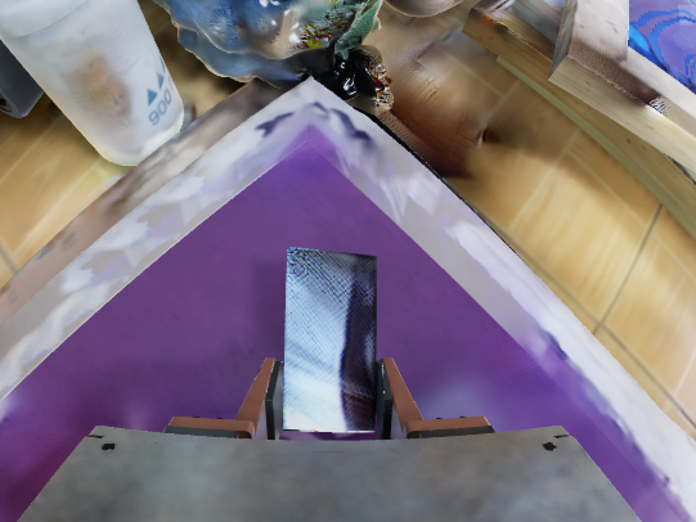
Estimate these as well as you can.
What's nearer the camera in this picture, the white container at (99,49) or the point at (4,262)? The white container at (99,49)
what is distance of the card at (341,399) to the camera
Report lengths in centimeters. 19.3 cm
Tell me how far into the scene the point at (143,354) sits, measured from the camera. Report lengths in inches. 10.7 in
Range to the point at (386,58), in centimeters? 39.6 cm
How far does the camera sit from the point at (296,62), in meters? 0.324 m
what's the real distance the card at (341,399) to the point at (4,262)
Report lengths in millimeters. 337 mm
